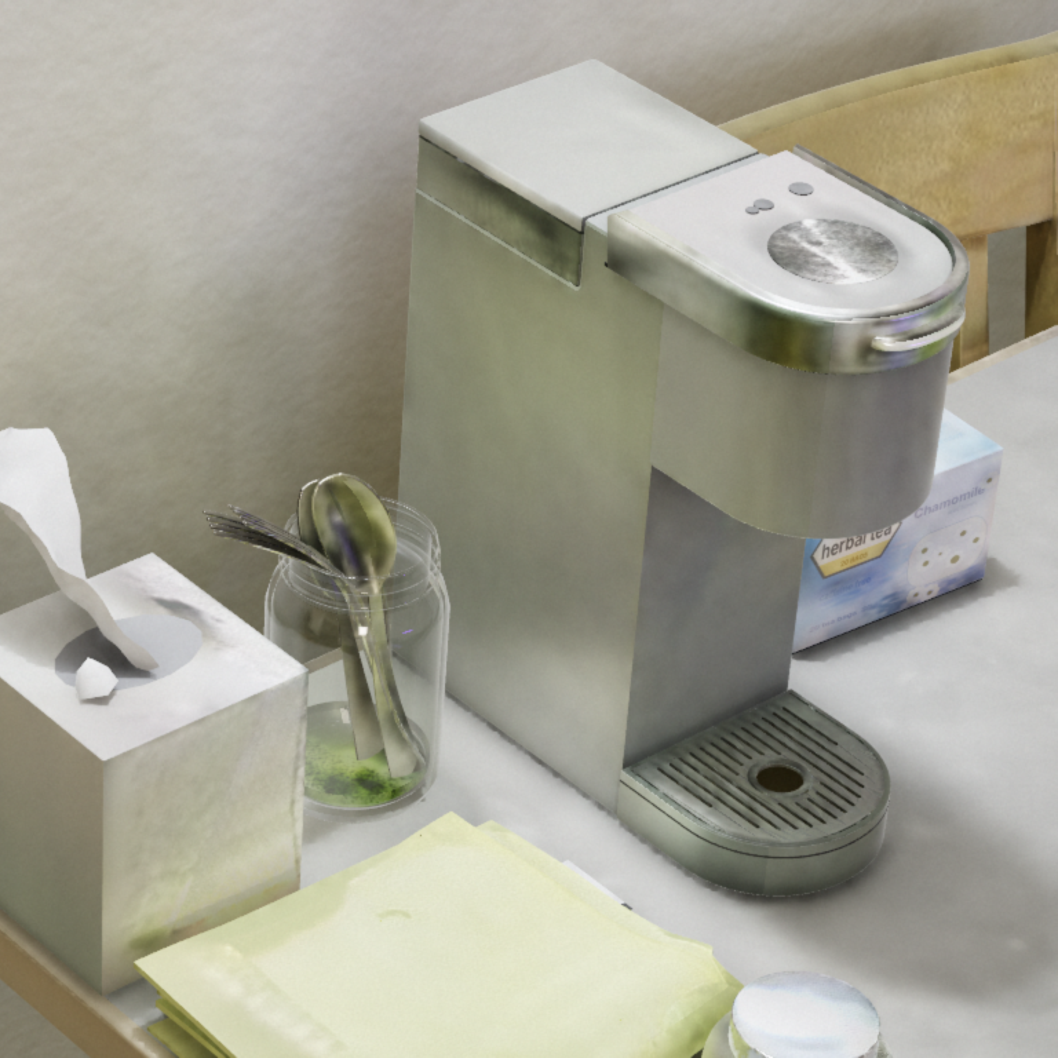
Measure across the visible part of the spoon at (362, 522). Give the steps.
Real size ≈ 3.4 cm
Opposite edges: (318, 538), (389, 514)
Size in pixels = √((389 - 318)² + (538 - 514)²) = 75 px
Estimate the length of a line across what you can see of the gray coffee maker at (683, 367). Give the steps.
Real size ≈ 29.0 cm
Opposite edges: (660, 750), (699, 117)
Size in pixels = √((699 - 660)² + (750 - 117)²) = 634 px
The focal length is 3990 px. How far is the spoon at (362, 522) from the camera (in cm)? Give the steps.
Distance = focal length · real size / size in pixels = 3990 · 3.4 / 75 = 180.9 cm
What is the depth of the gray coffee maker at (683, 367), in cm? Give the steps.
Distance = focal length · real size / size in pixels = 3990 · 29.0 / 634 = 182.5 cm
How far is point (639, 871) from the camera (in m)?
1.813
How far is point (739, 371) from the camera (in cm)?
166.8
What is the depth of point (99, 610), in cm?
169.3
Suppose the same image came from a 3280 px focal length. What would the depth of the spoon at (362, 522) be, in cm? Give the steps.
Distance = focal length · real size / size in pixels = 3280 · 3.4 / 75 = 148.7 cm
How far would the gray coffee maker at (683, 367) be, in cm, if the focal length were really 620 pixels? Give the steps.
Distance = focal length · real size / size in pixels = 620 · 29.0 / 634 = 28.4 cm
